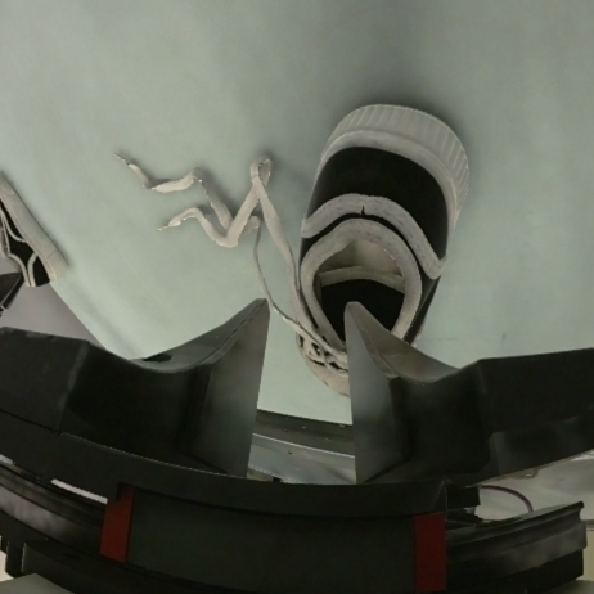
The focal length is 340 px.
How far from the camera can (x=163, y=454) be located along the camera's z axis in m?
0.06

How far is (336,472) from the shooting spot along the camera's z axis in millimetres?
680

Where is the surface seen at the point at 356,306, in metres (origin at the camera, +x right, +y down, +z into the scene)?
(0.024, 0.004, 0.135)

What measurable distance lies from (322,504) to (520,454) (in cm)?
2.0

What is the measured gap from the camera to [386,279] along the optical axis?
0.621 ft

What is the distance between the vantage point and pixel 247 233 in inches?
10.20

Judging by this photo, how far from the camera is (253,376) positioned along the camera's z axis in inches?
4.85

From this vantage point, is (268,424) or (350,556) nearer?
(350,556)

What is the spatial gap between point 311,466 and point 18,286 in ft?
2.30

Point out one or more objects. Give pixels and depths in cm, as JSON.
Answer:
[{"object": "lace", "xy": [220, 237], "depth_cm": 25.4}]

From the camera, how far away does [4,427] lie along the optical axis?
0.090ft

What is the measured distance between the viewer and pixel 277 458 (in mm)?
799

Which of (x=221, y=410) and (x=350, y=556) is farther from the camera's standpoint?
(x=221, y=410)

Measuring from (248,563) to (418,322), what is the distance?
16.3 cm

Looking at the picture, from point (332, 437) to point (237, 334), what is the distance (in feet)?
1.54

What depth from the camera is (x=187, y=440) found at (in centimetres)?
6.4

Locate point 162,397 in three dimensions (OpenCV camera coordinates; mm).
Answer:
(-24, 18, 56)

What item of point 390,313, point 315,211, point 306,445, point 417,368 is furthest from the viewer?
point 306,445
